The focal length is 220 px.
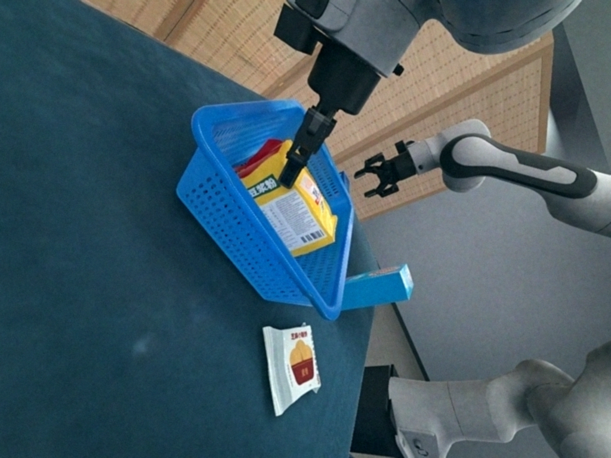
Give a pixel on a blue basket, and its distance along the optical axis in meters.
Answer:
[234, 139], 0.291 meters

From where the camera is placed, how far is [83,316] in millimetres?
162

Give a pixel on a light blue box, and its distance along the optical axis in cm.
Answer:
(363,292), 44.4 cm

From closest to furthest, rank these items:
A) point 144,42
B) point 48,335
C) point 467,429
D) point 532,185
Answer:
point 48,335
point 144,42
point 532,185
point 467,429

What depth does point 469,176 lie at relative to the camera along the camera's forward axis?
1.603 feet

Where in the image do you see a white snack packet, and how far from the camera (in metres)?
[296, 355], 0.296 metres

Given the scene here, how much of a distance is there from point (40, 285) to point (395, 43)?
34.7 centimetres

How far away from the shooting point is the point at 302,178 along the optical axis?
0.330 meters

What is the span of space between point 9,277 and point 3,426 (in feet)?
0.273

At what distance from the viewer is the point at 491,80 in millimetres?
985

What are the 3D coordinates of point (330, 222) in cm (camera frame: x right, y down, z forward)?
(4.2, -1.2, 37.9)

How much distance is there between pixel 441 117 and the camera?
1.109 meters

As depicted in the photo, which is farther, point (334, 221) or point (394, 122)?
point (394, 122)

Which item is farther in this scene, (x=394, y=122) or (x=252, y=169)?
(x=394, y=122)

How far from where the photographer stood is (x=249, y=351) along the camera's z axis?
0.885 feet

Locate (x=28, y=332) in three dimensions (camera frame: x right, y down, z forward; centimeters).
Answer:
(-17.5, 6.5, 14.0)

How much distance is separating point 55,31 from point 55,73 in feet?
0.169

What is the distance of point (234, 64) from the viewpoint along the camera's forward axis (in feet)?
3.351

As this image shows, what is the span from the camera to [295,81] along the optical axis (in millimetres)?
1193

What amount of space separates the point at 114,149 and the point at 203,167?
9.7cm
